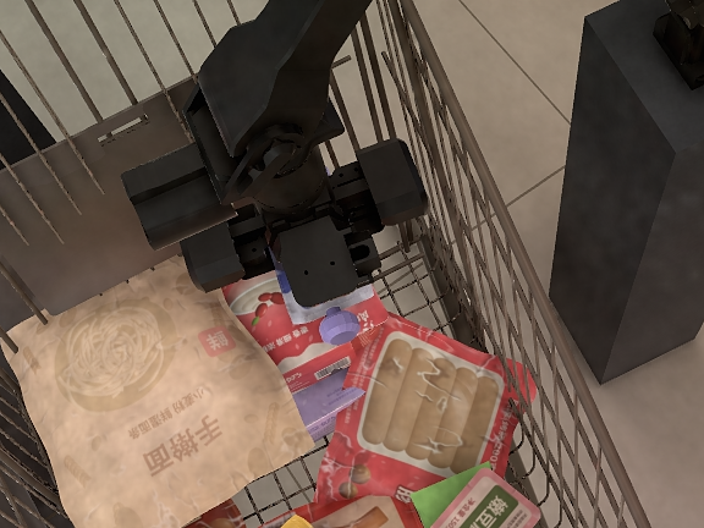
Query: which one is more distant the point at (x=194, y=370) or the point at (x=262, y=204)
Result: the point at (x=194, y=370)
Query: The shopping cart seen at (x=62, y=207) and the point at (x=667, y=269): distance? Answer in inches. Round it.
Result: 23 in
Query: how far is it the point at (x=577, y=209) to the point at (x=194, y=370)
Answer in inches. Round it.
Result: 19 in
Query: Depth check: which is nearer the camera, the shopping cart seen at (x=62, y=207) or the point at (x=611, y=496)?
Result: the point at (x=611, y=496)
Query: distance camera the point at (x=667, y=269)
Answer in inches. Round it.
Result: 44 in
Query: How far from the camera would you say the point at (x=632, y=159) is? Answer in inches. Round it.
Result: 37 in
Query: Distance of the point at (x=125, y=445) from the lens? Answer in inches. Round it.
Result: 35 in
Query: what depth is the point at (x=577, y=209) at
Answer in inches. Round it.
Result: 47 in
